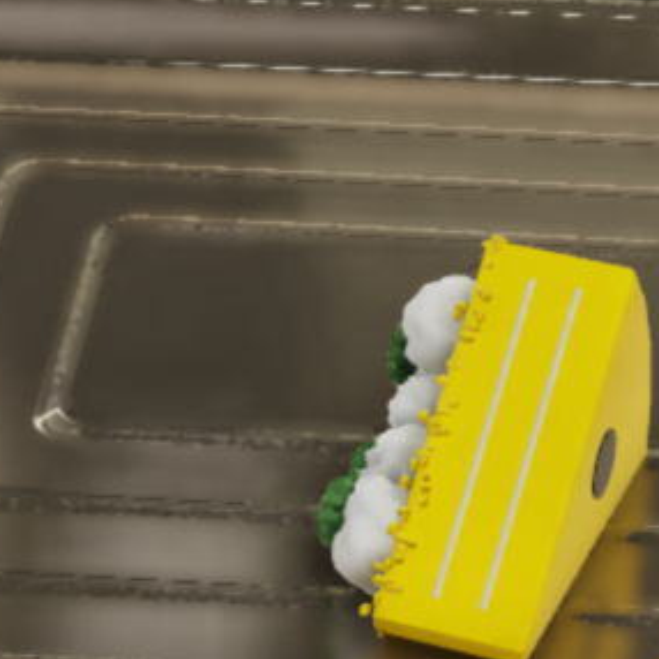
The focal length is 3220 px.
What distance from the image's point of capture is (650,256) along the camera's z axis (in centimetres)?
62.3

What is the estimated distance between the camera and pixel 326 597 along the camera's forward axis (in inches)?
20.78

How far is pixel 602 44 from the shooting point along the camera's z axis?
689 mm

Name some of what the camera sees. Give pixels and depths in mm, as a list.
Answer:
- yellow cake slice (473,374): 527 mm

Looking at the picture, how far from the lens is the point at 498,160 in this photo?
658 mm

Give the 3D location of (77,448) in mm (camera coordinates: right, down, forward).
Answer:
(-44, 21, 565)

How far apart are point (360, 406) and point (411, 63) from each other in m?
0.14

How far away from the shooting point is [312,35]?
0.69 metres

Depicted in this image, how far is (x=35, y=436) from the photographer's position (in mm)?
568

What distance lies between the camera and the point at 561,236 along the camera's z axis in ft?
2.07

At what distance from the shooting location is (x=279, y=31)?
0.69 m

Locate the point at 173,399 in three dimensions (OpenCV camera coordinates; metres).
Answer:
(-0.028, 0.013, 0.578)

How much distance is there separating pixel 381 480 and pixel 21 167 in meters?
0.15

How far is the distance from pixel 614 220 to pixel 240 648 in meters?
0.16
